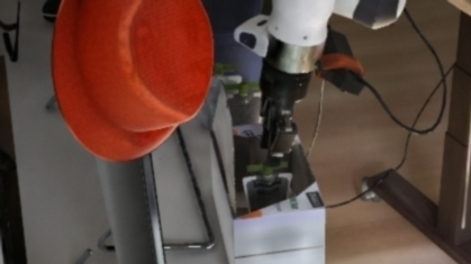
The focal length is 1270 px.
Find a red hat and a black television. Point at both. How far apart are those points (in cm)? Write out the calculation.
Red hat: at (98, 69), depth ~ 143.6 cm
Black television: at (137, 199), depth ~ 165.9 cm
Gap across the image ~ 15.1 cm
Depth gap = 165.9 - 143.6 = 22.3 cm
Total distance = sqrt(gap across the image**2 + depth gap**2) = sqrt(15.1**2 + 22.3**2) = 26.9 cm
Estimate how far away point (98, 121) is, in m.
1.489
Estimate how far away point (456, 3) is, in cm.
246.4
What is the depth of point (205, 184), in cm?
215.6
